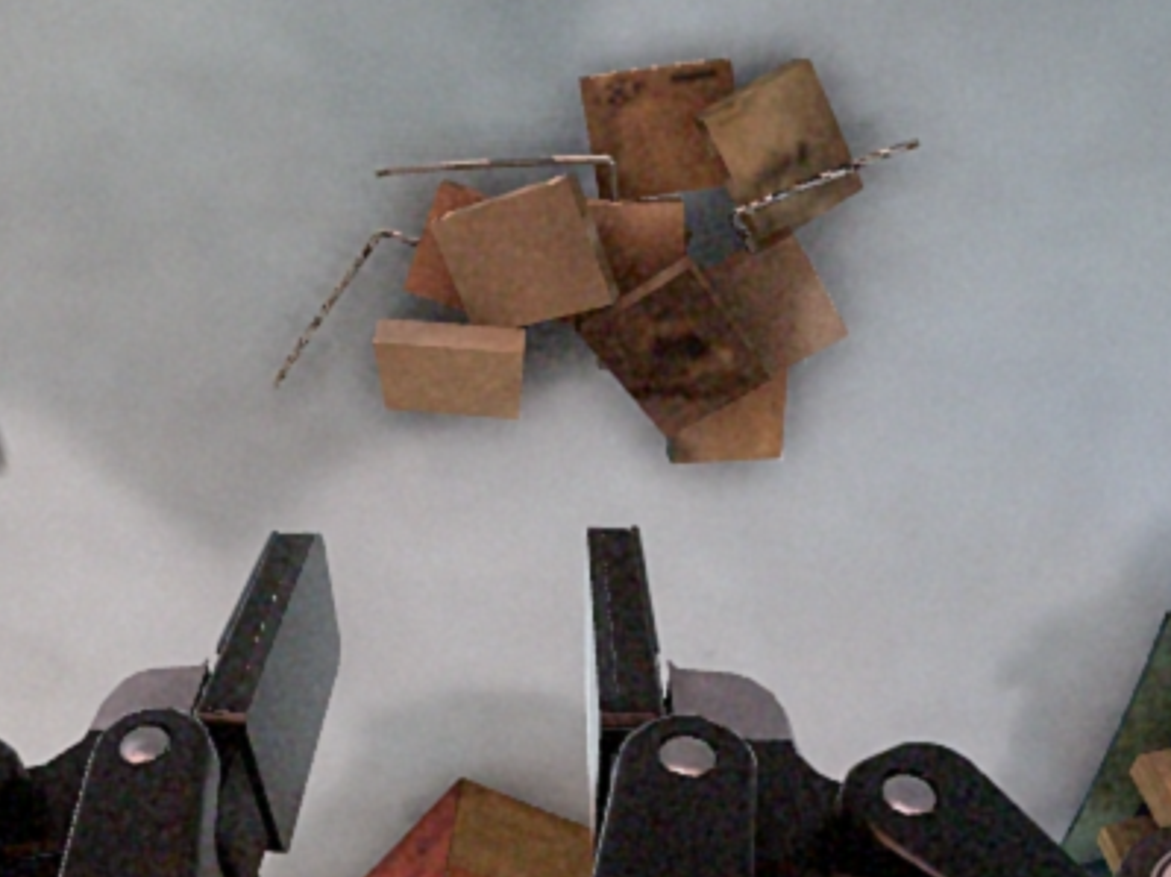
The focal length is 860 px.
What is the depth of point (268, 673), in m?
0.086
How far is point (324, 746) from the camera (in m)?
0.236
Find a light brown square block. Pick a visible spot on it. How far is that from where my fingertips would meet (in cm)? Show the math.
Where the fingertips would meet: at (457, 589), depth ≈ 11.6 cm
Light brown square block: at (435, 365), depth ≈ 16.2 cm
Forward = object depth - fingertip depth = 16.2 - 11.6 = 4.6 cm
Right of the fingertips ≈ -0.9 cm
Down from the fingertips ≈ -3.7 cm
Total distance = √(forward² + right² + down²) = √(4.6² + (-0.9)² + (-3.7)²) = 6.0 cm
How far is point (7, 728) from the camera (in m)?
0.241
